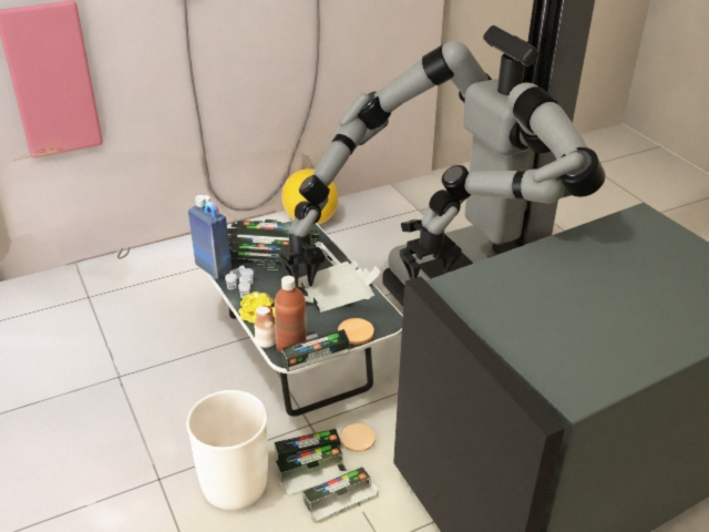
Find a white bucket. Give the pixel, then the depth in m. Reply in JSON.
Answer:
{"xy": [223, 421], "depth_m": 1.956}

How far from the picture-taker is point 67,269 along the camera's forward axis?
2673mm

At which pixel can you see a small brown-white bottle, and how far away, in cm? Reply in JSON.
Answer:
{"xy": [266, 335], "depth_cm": 197.0}

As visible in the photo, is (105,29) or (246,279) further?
(105,29)

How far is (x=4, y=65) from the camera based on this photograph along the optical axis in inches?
89.57

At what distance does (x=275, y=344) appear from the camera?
200.3cm

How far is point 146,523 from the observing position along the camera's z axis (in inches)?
73.89

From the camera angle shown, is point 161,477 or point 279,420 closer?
point 161,477

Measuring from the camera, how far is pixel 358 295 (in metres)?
2.164

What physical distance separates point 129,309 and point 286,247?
0.569 m

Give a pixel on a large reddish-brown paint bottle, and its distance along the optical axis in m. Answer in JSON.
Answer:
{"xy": [295, 313], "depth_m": 1.889}

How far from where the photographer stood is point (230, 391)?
6.262 feet

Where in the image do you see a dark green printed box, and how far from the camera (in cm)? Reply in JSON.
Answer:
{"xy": [291, 356], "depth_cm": 190.7}

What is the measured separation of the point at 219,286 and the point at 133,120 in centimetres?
69.2

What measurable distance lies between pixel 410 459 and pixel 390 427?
10.04 inches

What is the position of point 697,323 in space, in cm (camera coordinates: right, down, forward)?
(66.3, 11.0, 157.2)

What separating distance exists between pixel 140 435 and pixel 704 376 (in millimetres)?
1354

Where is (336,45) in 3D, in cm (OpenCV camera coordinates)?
(-6.1, -73.5, 271.9)

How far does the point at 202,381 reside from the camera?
2.256 metres

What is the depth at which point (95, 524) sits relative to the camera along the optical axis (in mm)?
1873
